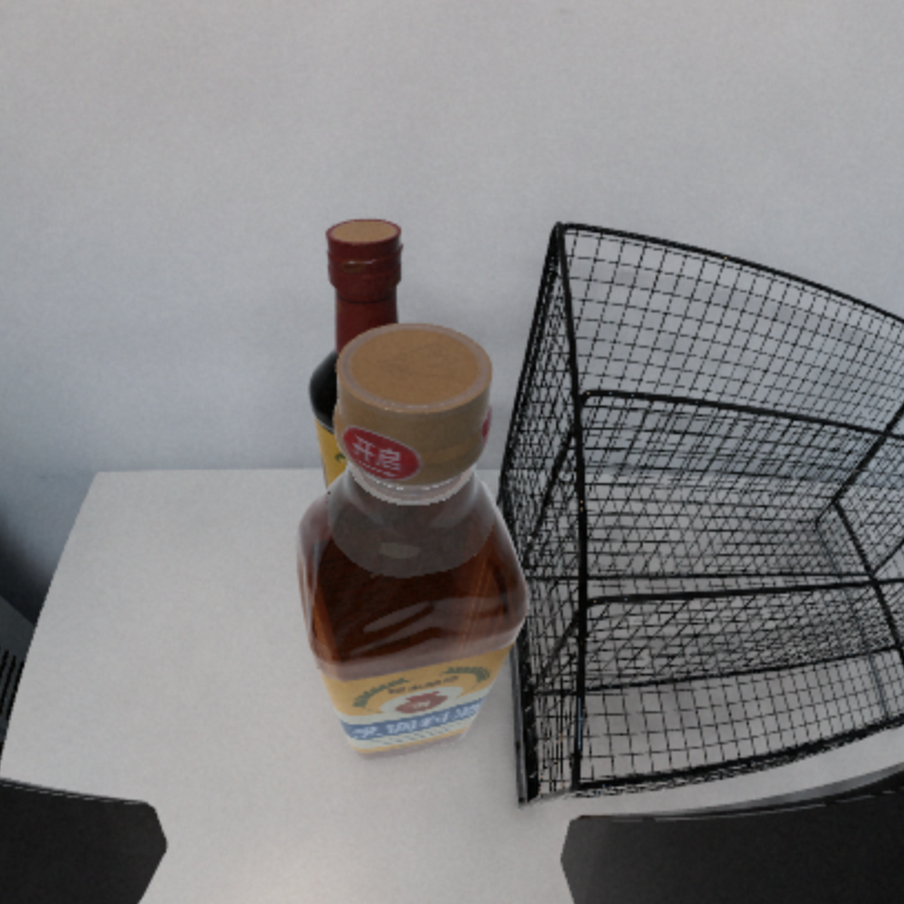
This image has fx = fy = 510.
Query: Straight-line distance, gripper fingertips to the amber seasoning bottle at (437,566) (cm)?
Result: The gap is 7.1 centimetres.
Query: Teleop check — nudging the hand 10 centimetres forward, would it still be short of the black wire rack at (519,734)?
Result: yes
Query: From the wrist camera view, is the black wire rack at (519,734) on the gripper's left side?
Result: no
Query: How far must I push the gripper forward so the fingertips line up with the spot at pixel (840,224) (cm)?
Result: Still 19.3 centimetres.
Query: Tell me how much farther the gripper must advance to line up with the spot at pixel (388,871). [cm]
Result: 14.3 centimetres or so.
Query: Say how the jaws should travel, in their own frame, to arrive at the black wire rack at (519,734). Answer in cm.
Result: The gripper should go 8.1 centimetres to the right, 11.9 centimetres down and 20.4 centimetres forward.
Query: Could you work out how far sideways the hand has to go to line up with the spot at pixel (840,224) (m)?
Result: 0.318 metres to the right, more or less.
